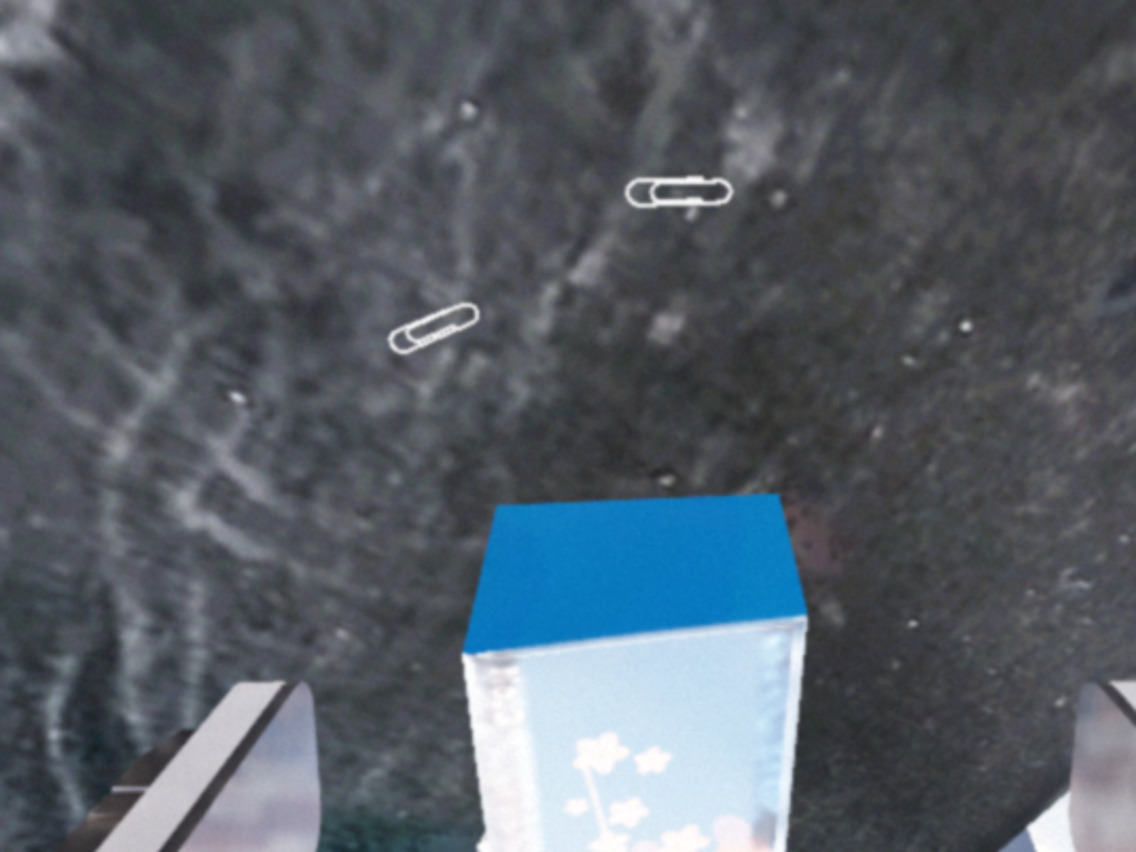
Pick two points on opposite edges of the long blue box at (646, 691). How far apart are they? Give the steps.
Physical span: about 4.9 cm
Opposite edges: (468, 691), (799, 691)
Span in pixels = 799 - 468 = 331 px
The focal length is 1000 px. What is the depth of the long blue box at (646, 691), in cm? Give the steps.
Distance from the camera = focal length * physical span / span in pixels = 1000 * 4.9 / 331 = 14.8 cm
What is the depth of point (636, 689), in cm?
14.9
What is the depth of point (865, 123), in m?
0.255
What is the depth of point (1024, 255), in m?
0.271
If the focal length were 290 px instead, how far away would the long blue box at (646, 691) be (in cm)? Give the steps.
Distance from the camera = focal length * physical span / span in pixels = 290 * 4.9 / 331 = 4.3 cm
